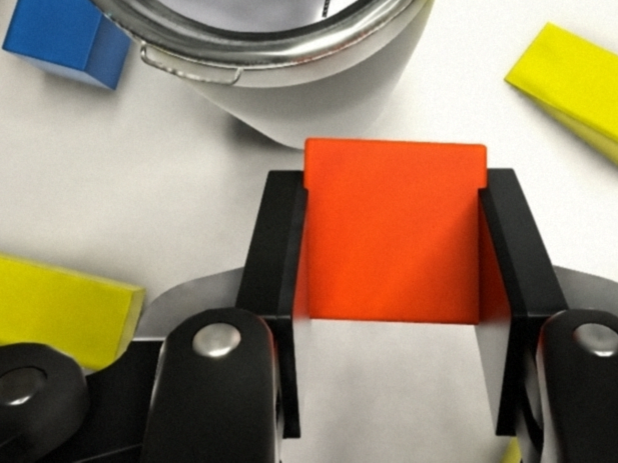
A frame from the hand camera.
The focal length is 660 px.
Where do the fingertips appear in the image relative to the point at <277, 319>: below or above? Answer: above
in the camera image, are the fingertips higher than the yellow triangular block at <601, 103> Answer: no
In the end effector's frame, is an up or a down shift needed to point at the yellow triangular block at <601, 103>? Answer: down
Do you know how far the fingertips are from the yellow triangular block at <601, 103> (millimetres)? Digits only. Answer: 149
